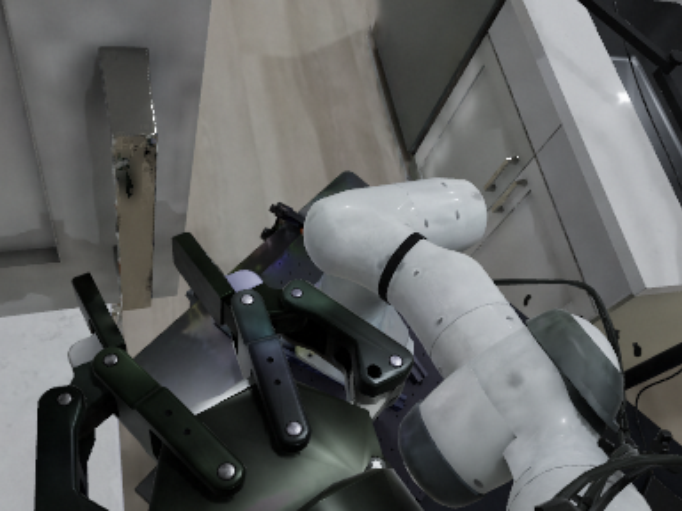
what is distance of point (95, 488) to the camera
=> 0.82 metres.
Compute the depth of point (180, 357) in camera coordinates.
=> 1.08 metres.
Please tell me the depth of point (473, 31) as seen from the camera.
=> 1.81 metres.
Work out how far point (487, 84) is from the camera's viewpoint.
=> 1.81 metres.
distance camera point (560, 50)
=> 1.46 metres.
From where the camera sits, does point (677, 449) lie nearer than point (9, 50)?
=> No.
